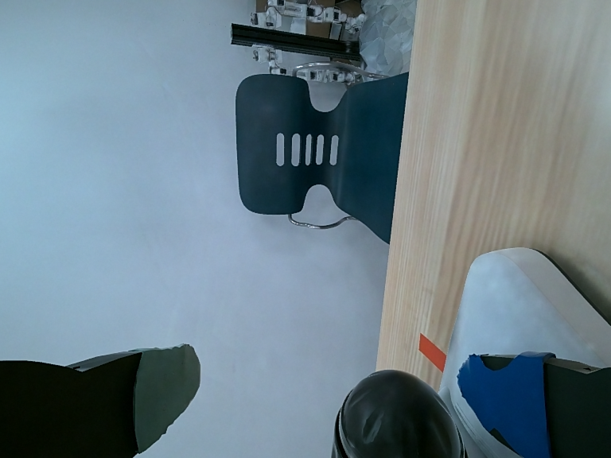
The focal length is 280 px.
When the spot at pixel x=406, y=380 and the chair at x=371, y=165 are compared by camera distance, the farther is the chair at x=371, y=165.
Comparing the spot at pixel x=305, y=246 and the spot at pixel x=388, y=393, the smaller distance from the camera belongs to the spot at pixel x=388, y=393.
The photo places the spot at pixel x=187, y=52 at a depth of 139cm.
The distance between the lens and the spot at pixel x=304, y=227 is 111cm.
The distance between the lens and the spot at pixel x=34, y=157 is 94cm.
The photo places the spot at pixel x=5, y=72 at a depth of 106cm.
